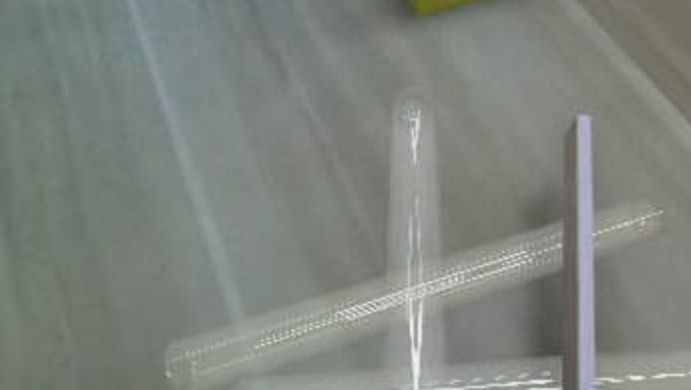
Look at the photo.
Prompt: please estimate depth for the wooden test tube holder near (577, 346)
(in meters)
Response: 0.082 meters

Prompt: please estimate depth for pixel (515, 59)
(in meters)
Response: 0.164 meters

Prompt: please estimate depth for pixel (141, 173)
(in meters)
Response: 0.157 meters

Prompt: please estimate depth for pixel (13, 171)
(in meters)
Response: 0.165 meters

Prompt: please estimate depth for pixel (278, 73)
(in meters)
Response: 0.175 meters

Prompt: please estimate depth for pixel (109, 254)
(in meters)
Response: 0.142 meters

